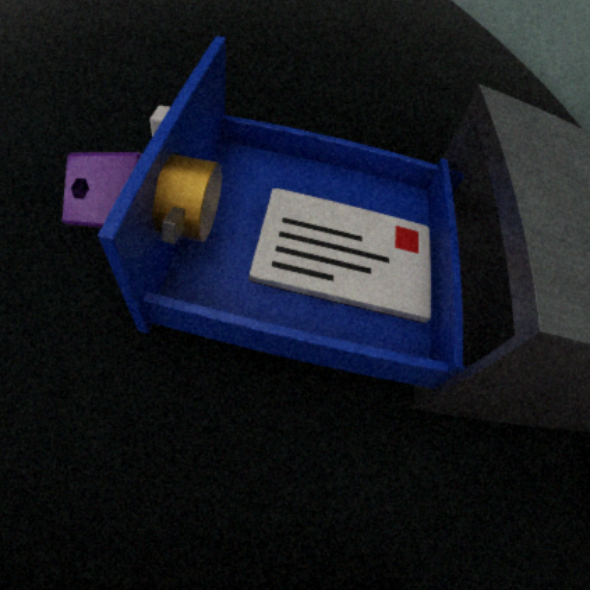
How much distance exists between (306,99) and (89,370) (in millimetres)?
172

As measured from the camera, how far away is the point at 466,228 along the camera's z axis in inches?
6.27

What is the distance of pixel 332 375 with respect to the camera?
0.13 meters

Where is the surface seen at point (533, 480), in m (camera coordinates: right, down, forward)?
(0.093, 0.070, 0.126)

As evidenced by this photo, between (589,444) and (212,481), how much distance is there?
0.15 meters

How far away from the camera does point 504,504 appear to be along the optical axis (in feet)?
0.40

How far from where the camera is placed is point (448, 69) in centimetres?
25.3

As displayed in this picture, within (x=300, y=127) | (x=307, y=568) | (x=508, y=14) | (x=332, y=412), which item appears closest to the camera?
(x=307, y=568)

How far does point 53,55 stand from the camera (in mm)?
201

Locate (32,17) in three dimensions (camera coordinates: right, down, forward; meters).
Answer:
(-0.209, -0.233, 0.229)

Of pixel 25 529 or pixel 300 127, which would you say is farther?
pixel 300 127

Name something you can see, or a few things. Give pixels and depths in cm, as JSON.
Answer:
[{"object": "white rectangular card", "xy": [297, 255], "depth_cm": 12.9}, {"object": "cabinet", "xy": [553, 290], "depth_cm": 8.1}]

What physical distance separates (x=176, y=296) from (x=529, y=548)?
0.513 feet

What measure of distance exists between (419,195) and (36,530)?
0.18 m

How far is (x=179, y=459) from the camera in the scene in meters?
0.11

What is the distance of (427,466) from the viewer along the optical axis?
12.4cm

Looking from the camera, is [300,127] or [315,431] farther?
[300,127]

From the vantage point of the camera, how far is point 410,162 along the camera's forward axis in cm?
14.9
